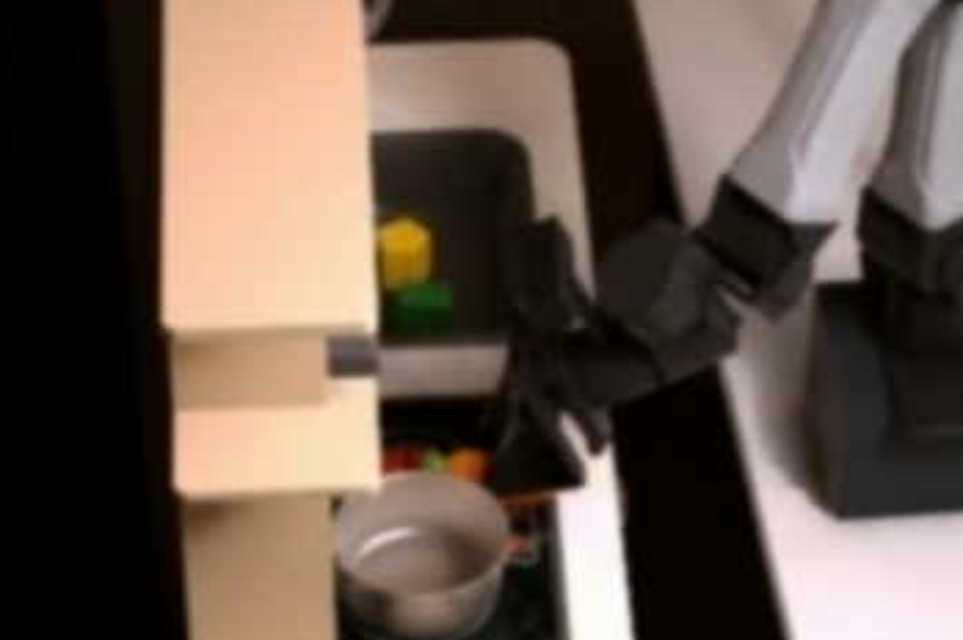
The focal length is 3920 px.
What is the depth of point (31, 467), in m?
3.580
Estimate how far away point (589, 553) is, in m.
2.700
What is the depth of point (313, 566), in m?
2.519
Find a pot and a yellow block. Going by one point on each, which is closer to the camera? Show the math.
Pot: pixel (415, 588), depth ≈ 267.3 cm
Yellow block: pixel (406, 249), depth ≈ 296.6 cm
Comparison: 267.3 < 296.6
Answer: pot
